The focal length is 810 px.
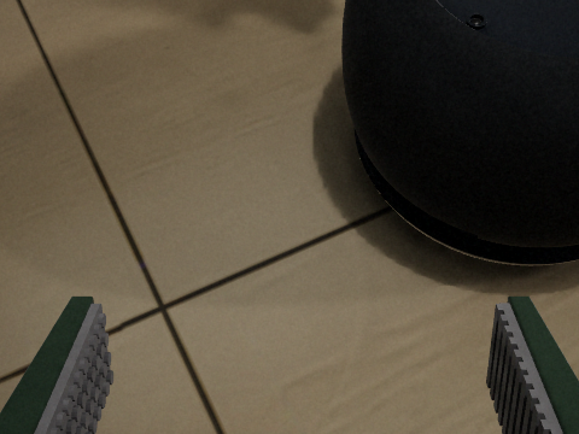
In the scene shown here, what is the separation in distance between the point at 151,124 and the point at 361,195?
113 millimetres

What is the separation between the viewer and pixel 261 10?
45.2 cm

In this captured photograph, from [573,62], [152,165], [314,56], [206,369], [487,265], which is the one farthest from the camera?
[314,56]

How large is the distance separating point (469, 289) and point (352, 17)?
0.13m

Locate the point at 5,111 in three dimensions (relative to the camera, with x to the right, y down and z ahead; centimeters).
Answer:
(-14.5, -5.4, 41.4)

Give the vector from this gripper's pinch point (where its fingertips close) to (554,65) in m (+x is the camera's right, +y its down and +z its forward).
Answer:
(0.085, -0.072, 0.069)

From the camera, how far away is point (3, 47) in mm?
438

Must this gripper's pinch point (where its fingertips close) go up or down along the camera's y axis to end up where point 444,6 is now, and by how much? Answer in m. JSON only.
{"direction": "up", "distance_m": 0.097}

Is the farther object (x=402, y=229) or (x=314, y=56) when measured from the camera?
(x=314, y=56)

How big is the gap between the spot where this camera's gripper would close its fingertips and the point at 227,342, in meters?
0.15

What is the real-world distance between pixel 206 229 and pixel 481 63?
0.515 feet

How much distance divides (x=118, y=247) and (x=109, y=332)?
42 mm

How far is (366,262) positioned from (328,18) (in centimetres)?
15.6

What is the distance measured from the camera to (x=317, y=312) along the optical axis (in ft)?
1.15

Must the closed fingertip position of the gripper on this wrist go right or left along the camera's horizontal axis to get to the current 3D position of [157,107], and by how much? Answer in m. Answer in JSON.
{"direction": "left", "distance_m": 0.070}

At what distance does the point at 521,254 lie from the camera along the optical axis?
0.36 metres

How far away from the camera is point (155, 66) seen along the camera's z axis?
430 mm

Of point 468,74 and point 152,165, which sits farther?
point 152,165

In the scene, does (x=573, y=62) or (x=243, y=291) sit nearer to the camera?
(x=573, y=62)

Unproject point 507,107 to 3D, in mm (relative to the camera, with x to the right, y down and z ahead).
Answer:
(73, -37, 269)

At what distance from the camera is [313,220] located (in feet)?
1.23

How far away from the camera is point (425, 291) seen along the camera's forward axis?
355 millimetres

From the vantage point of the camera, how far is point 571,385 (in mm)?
149

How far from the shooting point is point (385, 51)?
29.2 cm

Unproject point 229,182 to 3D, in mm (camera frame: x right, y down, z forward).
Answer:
(-29, -16, 388)

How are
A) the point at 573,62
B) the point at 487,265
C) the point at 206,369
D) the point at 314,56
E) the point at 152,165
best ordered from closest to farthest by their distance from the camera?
the point at 573,62 → the point at 206,369 → the point at 487,265 → the point at 152,165 → the point at 314,56

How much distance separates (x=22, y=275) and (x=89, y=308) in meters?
0.20
